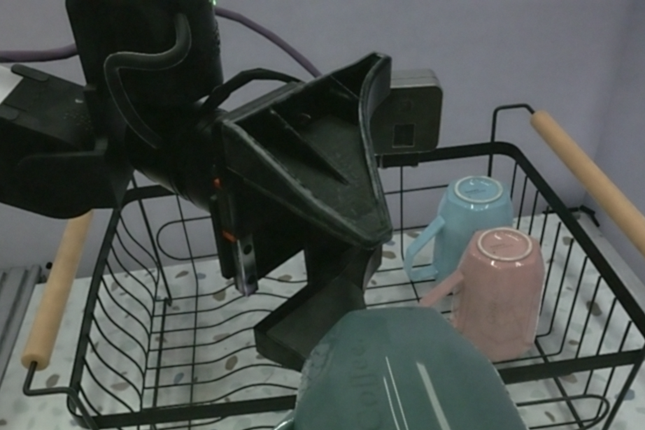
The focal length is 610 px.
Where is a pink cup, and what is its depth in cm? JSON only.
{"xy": [514, 266], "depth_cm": 52.5}
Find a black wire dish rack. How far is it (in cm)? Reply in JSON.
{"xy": [63, 277], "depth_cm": 47.1}
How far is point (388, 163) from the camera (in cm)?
37.6
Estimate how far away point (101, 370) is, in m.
0.667
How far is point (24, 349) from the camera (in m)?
0.413
